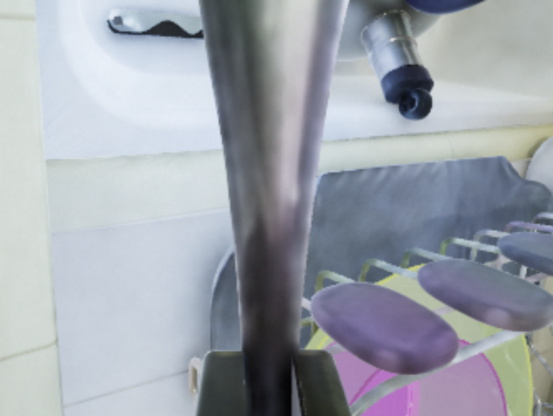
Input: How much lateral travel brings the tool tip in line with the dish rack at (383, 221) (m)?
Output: Looks like 0.088 m to the right.
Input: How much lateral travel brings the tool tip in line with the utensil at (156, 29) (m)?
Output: Looks like 0.076 m to the left.
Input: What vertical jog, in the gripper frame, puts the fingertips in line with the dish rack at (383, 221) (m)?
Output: Shift 0.038 m down.
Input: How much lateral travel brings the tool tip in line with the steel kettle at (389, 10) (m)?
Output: Looks like 0.107 m to the right.
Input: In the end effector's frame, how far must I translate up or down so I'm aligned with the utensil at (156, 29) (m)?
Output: Shift 0.094 m up.
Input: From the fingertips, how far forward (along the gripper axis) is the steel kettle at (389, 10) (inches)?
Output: Roughly 11.7 in.
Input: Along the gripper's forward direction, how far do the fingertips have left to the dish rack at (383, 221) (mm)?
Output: 225 mm ahead.
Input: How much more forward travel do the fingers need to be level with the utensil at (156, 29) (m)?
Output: The utensil at (156, 29) is 0.335 m ahead.
